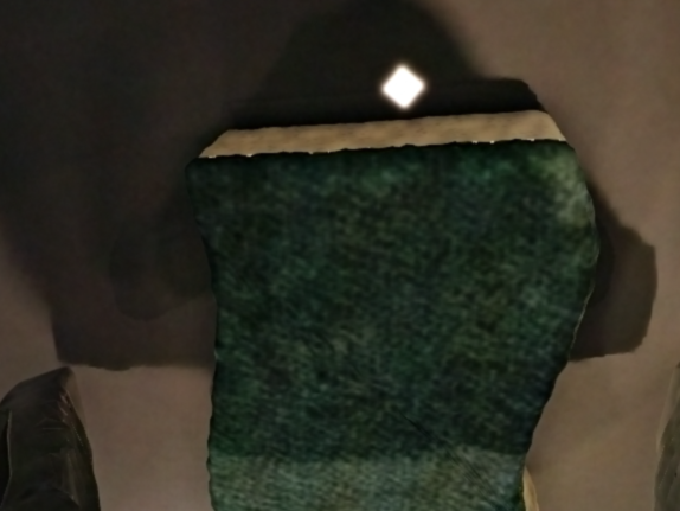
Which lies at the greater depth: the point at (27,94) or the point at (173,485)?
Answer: the point at (173,485)
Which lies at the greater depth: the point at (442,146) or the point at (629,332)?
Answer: the point at (629,332)
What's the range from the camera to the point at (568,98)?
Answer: approx. 137 millimeters
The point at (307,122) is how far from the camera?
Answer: approx. 139 millimeters
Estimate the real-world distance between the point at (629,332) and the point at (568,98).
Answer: approx. 63 millimeters
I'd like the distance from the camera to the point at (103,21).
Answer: approx. 130 millimeters
